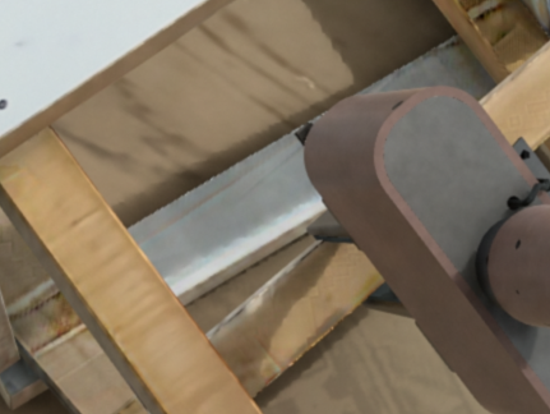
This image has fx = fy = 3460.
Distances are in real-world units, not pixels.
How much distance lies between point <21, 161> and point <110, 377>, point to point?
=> roughly 22 cm
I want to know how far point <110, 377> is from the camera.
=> Depth: 144 cm.
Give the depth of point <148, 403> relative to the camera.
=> I'd estimate 121 cm.
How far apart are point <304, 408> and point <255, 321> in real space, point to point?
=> They're about 9 cm apart.
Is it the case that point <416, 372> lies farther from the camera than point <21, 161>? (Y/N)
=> Y
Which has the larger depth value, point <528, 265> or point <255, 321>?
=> Point <255, 321>, it's more distant.
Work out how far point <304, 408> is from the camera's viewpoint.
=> Depth: 147 cm.
